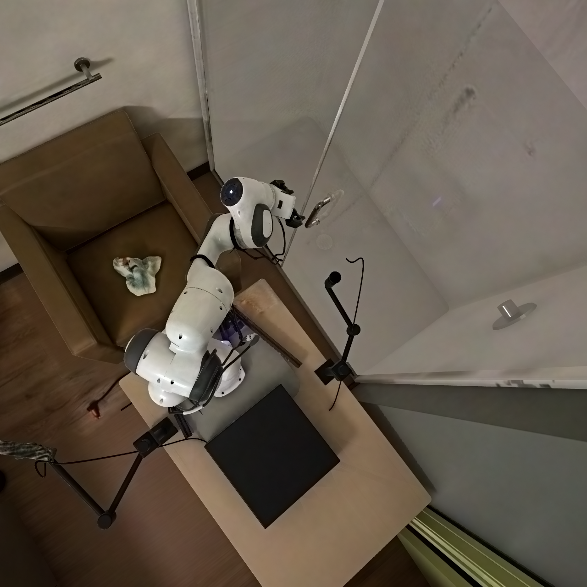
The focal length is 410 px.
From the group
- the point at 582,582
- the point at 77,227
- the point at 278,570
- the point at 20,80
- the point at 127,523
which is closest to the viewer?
the point at 582,582

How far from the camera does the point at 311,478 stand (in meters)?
1.476

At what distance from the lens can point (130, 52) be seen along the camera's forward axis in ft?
4.821

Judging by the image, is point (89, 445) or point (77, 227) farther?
point (89, 445)

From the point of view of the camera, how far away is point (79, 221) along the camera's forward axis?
1.815 meters

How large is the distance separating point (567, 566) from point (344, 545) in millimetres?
765

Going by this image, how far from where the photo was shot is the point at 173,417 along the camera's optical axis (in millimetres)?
1546

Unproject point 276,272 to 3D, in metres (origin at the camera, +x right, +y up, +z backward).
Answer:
(-0.101, 0.126, -2.488)

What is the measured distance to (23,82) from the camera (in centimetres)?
132.8

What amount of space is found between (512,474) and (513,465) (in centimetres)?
4.8

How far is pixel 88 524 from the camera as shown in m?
2.089

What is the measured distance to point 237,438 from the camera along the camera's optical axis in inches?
58.02

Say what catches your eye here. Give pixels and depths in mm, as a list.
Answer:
- towel (136,269): 1860 mm

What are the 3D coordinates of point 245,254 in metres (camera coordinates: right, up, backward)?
(-0.290, 0.234, -2.485)

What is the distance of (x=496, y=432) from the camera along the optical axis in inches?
36.26

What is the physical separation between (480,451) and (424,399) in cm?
31.7

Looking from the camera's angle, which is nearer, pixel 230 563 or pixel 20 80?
pixel 20 80

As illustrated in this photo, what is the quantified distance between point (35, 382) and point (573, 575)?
2.384 metres
